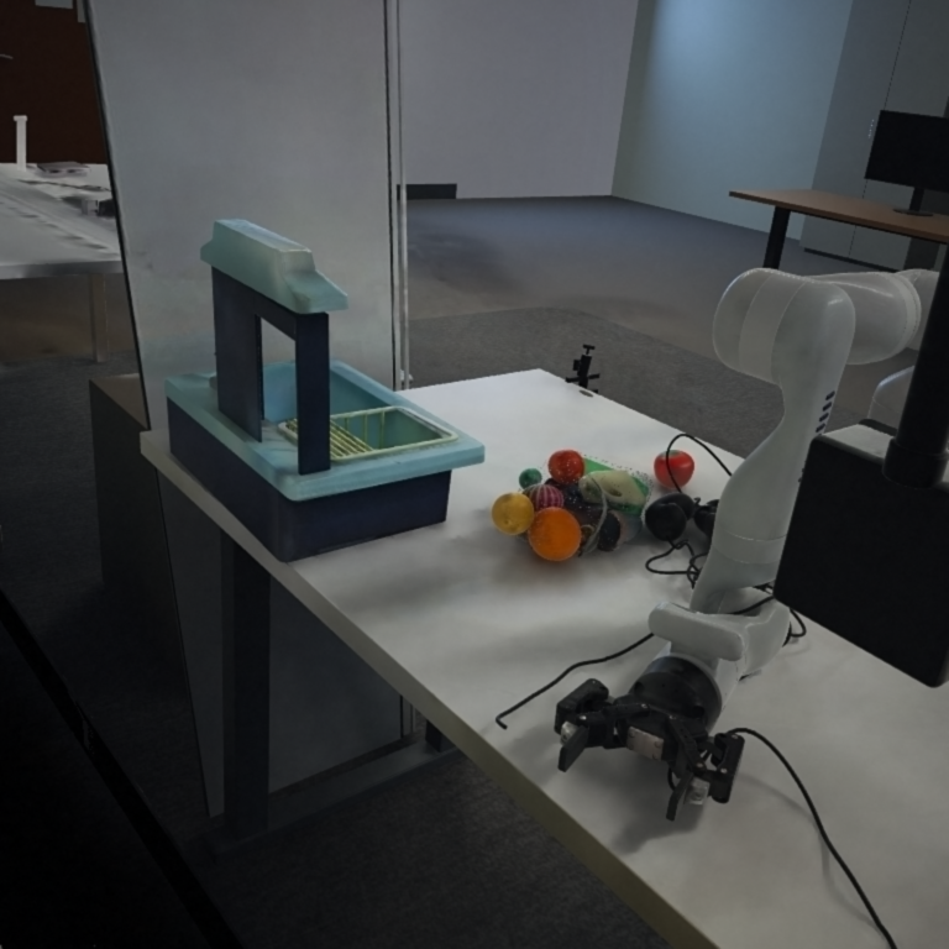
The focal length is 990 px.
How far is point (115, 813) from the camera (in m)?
1.722
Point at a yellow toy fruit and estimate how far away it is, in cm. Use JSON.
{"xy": [513, 514], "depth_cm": 113.2}
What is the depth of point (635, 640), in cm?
102.0
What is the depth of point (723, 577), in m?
0.960
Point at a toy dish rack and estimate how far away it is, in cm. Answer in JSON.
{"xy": [382, 451], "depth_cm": 112.5}
